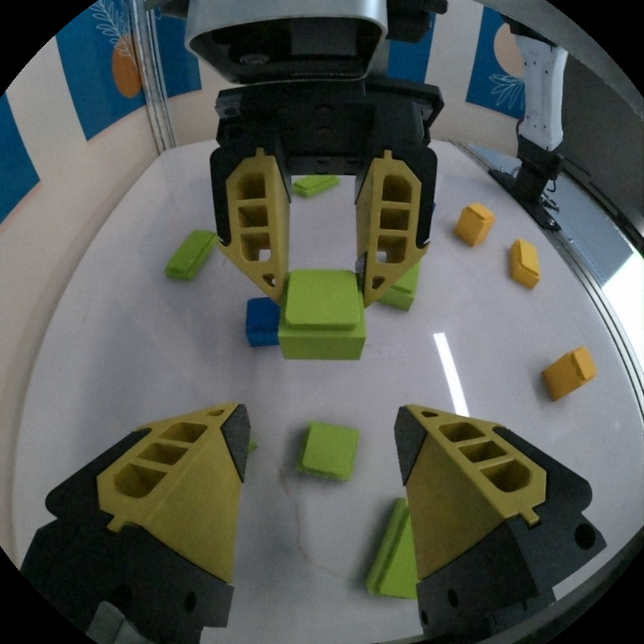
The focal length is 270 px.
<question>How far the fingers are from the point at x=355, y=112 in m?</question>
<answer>The fingertips are 0.117 m from the point at x=355, y=112.</answer>
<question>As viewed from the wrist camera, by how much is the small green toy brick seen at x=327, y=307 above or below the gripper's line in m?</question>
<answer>About 0.036 m up.</answer>
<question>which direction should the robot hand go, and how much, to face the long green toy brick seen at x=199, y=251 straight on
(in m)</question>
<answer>It needs 0.121 m to the left and 0.028 m up.</answer>
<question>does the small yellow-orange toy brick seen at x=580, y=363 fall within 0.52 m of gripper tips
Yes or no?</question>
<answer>yes</answer>
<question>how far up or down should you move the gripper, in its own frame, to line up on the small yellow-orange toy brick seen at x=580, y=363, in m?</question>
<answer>The up/down move of the end effector in its own frame that lines it up with the small yellow-orange toy brick seen at x=580, y=363 is 0.022 m down.</answer>
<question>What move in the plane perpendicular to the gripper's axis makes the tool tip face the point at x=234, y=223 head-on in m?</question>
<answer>Go 0.032 m to the left and 0.066 m up.</answer>
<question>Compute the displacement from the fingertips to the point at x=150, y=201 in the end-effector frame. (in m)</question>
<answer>0.265 m to the left, 0.095 m up and 0.319 m forward from the fingertips.</answer>
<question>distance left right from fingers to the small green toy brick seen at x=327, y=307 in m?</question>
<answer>That's 0.003 m to the right.</answer>
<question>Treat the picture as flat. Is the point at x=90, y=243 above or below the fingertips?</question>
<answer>In the picture, the point at x=90, y=243 is above the fingertips.</answer>
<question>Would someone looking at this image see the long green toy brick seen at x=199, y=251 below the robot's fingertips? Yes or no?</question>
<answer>No.</answer>
